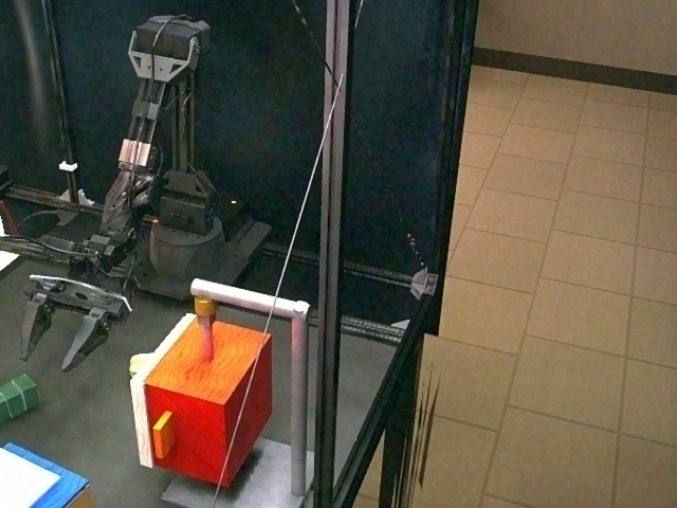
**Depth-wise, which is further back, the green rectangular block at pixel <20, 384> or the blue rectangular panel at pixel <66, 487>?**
green rectangular block

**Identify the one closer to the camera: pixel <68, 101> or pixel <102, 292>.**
pixel <102, 292>

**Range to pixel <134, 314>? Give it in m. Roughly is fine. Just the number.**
1.5

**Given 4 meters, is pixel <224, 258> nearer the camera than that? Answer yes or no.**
yes

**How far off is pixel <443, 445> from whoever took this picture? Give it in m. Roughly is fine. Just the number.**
2.3

